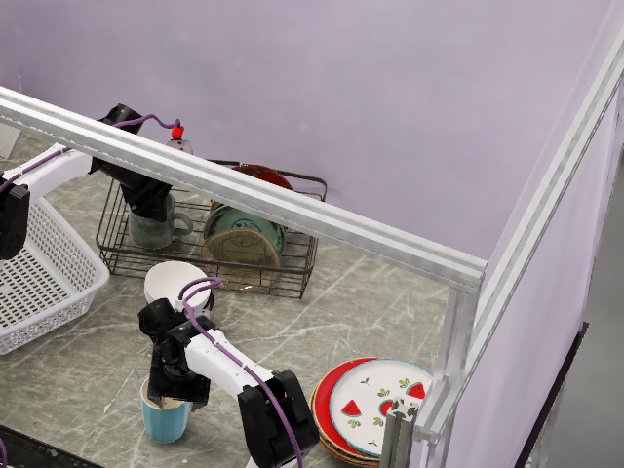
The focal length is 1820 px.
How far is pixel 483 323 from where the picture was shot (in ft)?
7.31

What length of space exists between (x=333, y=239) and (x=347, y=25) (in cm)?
121.3

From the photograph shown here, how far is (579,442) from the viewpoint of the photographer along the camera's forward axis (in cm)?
419.1

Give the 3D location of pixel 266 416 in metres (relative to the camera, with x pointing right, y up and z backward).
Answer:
(-0.066, -0.266, -2.647)

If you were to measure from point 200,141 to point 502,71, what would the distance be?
716 mm

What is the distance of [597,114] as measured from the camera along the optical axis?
2498 millimetres

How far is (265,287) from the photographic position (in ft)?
10.98

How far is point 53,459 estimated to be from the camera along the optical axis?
3.11 metres

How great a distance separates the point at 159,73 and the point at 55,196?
31.7 cm

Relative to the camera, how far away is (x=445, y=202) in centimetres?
338.9

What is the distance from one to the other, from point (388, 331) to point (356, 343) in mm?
68

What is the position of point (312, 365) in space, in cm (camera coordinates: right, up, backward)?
(0.1, -23.7, -328.7)

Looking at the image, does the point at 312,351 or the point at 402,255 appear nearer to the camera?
the point at 402,255

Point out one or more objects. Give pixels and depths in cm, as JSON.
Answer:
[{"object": "light grey plastic bin", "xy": [55, 215], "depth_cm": 336.5}, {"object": "dark wire dish rack", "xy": [179, 257], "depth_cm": 329.6}]

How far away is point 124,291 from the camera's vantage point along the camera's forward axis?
11.114ft

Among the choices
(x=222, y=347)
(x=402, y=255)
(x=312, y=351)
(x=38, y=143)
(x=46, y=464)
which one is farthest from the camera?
(x=38, y=143)

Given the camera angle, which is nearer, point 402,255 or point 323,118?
point 402,255

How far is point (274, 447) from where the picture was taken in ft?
8.70
